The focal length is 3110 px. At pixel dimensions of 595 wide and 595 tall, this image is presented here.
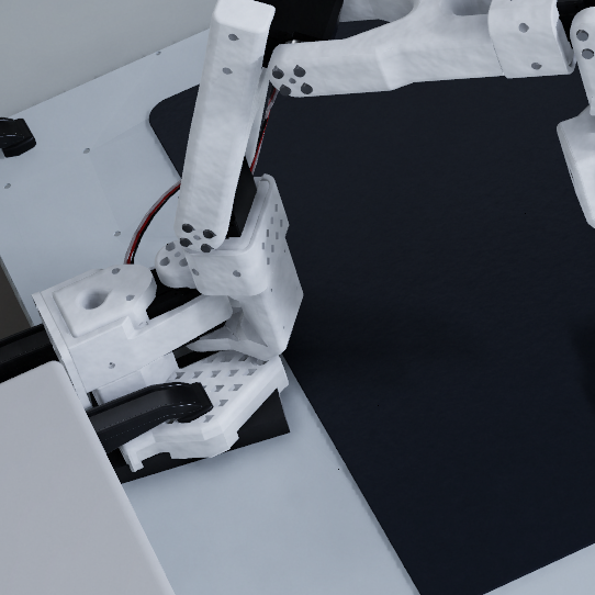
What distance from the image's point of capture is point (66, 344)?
4.744ft

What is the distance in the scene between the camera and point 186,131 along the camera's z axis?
1648mm

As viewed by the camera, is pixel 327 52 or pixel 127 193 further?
pixel 127 193

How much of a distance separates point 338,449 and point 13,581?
43.6 cm

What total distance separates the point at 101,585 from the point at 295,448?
44.5cm

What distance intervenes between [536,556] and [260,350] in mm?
173

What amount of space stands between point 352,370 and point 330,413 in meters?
0.028

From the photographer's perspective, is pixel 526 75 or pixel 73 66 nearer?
pixel 526 75

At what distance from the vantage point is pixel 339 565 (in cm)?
141.7

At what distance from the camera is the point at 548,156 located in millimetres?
1571

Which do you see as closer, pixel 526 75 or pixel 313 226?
pixel 526 75

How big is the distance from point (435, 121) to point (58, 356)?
0.255m

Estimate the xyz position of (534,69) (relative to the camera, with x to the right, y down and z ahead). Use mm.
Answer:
(97, -94, 1282)

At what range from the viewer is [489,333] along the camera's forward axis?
1.495 metres

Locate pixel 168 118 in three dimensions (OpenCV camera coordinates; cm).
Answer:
(-6.9, -9.6, 165.8)

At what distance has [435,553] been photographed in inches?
55.36

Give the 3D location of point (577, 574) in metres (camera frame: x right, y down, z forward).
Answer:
(0.124, 0.123, 1.382)

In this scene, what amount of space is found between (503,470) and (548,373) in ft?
0.200

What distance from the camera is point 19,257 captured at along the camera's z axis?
5.287ft

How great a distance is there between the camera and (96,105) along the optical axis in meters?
1.682

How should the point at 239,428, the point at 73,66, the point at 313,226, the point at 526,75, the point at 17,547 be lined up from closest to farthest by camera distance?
the point at 17,547, the point at 526,75, the point at 239,428, the point at 313,226, the point at 73,66

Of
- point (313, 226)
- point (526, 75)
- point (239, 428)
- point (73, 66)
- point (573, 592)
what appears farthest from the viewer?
point (73, 66)

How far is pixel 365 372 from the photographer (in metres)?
1.495
